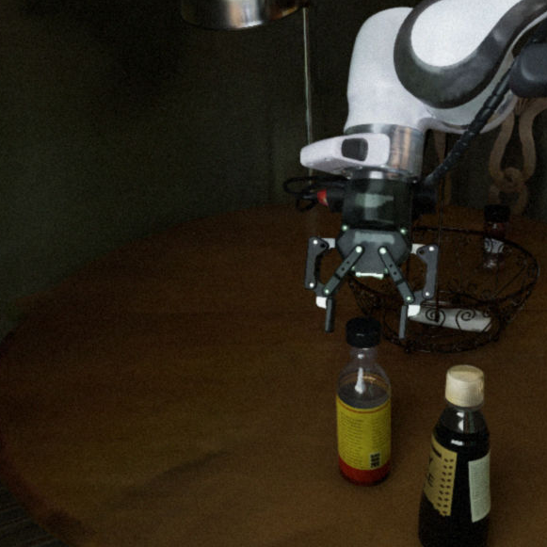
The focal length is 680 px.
Input: The spot at column 62, row 417 and the dark sauce bottle at pixel column 467, row 500: which is further from the camera?
Output: the spot at column 62, row 417
Input: Does the chair at pixel column 522, row 106 appear deeper in the image than the wire basket at pixel column 451, row 306? Write 1 for yes and 0 for no.
Output: 1
Input: What depth would a depth sensor at the camera report for the spot at column 429, row 103?
Output: 63.0 centimetres
